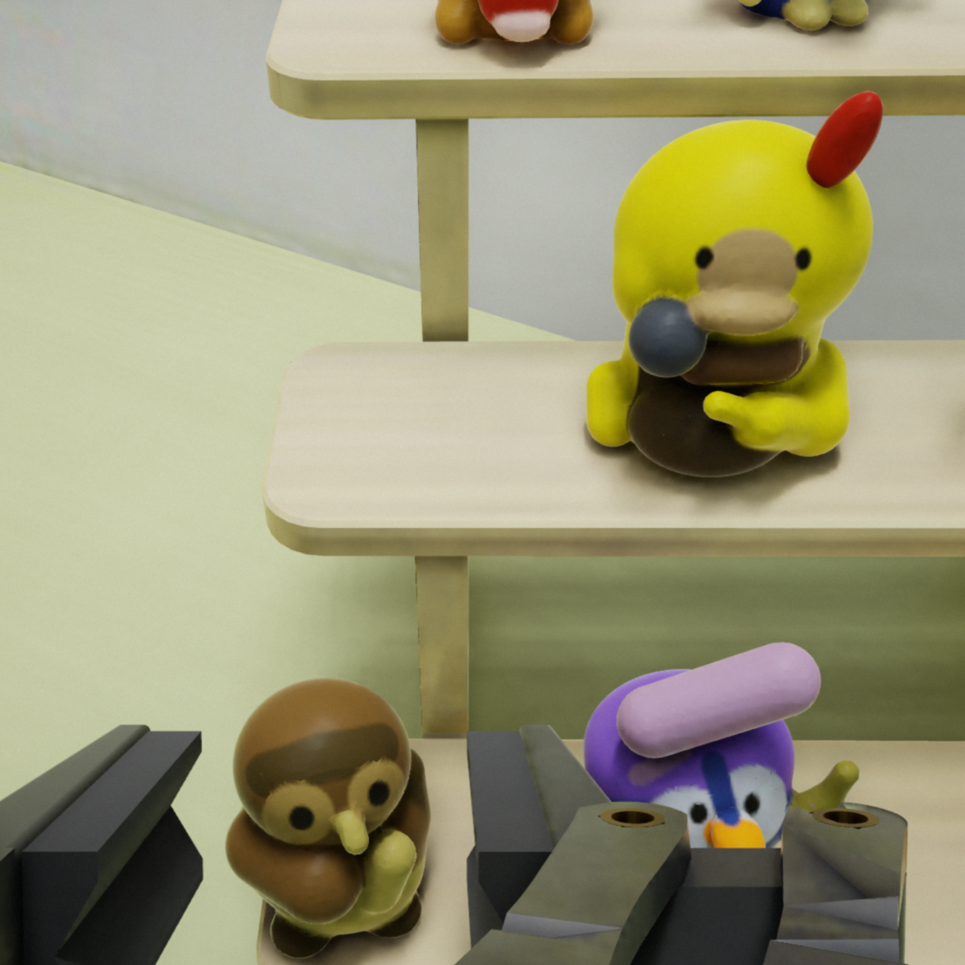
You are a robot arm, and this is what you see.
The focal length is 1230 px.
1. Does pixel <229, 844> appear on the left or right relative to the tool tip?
left
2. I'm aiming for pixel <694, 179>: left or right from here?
right
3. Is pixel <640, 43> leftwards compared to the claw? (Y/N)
N
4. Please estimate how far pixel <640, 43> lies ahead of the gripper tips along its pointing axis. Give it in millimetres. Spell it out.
thirty-eight millimetres
